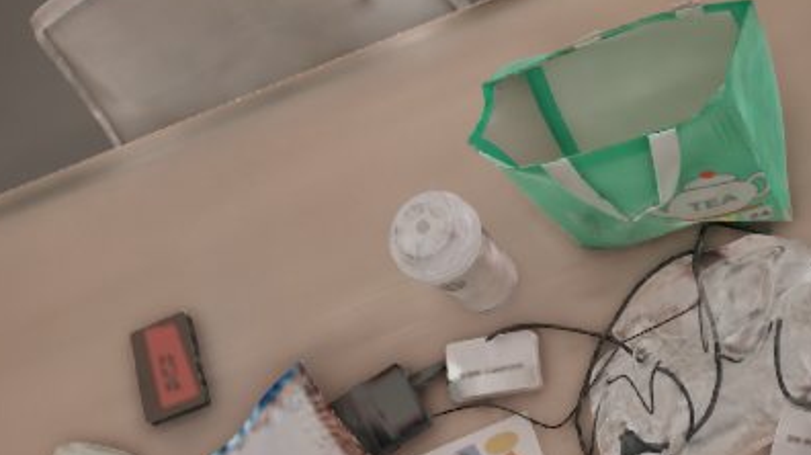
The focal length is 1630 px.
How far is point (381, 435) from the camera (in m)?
1.760
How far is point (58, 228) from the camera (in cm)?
197.4
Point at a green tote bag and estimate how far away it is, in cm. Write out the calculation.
Location: (578, 111)
Opposite edges: (477, 153), (779, 104)
Apparent span = sqrt((779 - 477)**2 + (153 - 104)**2) = 306 px
Physical span ~ 30.5 cm
Depth = focal length * physical span / apparent span = 1630 * 30.5 / 306 = 162.5 cm
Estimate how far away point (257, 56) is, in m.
2.000
